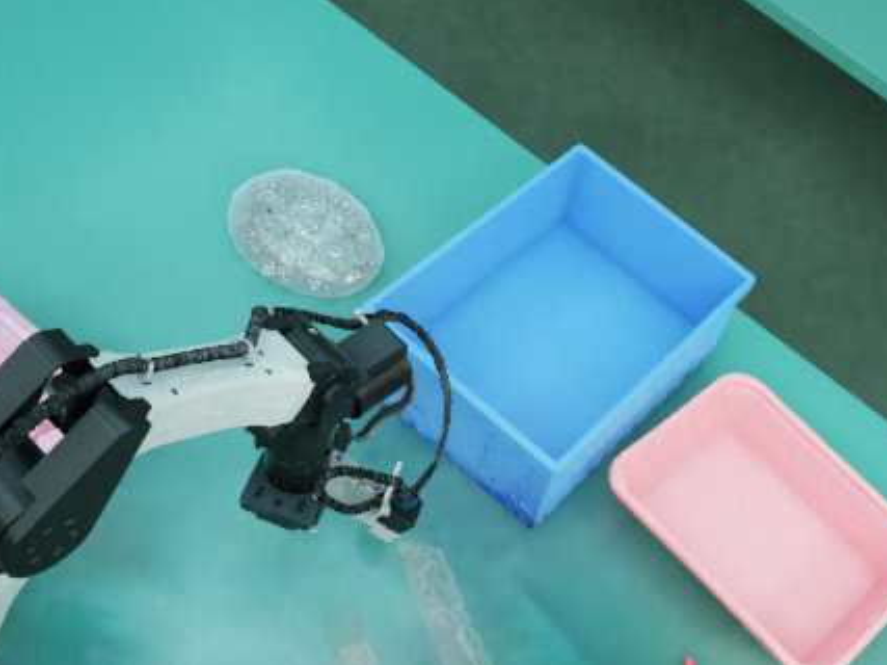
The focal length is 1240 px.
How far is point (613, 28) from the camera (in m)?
2.744
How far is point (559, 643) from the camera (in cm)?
118.0
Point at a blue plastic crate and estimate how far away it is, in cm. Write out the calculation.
Position in the image: (584, 275)
Edges: (464, 228), (647, 415)
Span in the image = √((647 - 464)² + (415 - 228)²) = 262 px
Real span ≈ 27.3 cm
Depth = focal length · real span / span in the image = 1240 · 27.3 / 262 = 129.2 cm
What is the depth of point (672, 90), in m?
2.677
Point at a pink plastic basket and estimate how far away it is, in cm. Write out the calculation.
Position in the image: (819, 564)
Edges: (669, 416), (881, 629)
Span in the image = √((881 - 669)² + (629 - 416)²) = 301 px
Real span ≈ 29.5 cm
Depth = focal length · real span / span in the image = 1240 · 29.5 / 301 = 121.5 cm
